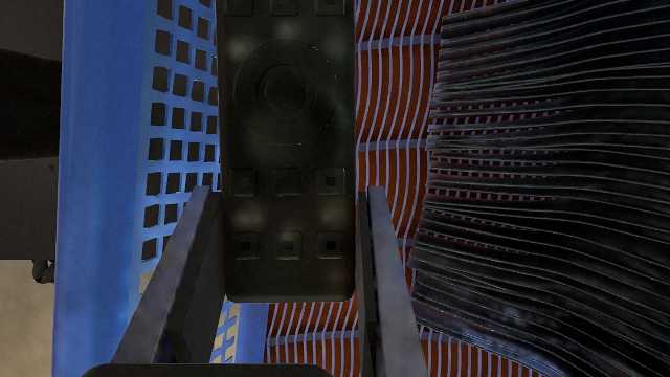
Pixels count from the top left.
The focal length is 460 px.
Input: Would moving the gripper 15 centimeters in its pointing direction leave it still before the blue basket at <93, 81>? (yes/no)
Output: no
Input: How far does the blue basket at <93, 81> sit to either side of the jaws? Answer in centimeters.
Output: left by 7.5 centimeters
